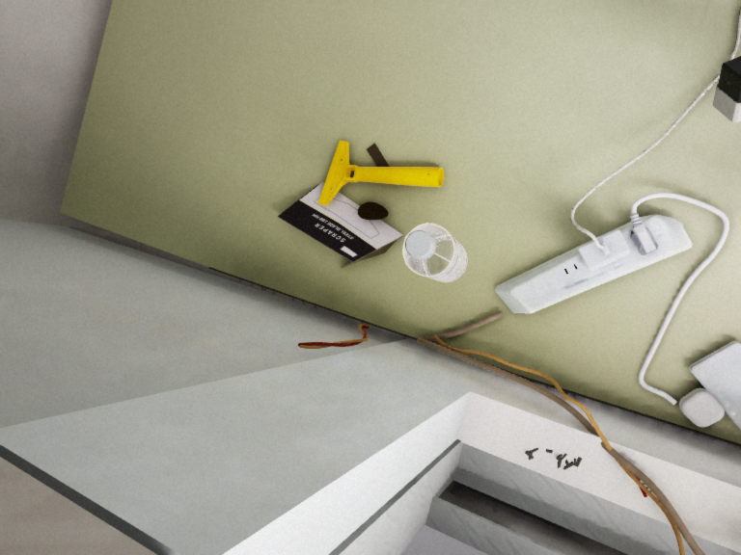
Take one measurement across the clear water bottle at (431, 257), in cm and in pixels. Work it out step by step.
Actual size: about 6.4 cm
Endpoints: (415, 273), (453, 236)
Apparent size = sqrt((453 - 415)^2 + (273 - 236)^2) = 53 px
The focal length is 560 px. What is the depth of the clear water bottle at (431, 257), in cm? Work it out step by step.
Depth = focal length * actual size / apparent size = 560 * 6.4 / 53 = 67.6 cm
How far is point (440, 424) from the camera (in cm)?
57.4
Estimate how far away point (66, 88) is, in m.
1.215
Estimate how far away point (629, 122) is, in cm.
72.8
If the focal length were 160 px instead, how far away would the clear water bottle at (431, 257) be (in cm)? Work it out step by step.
Depth = focal length * actual size / apparent size = 160 * 6.4 / 53 = 19.3 cm
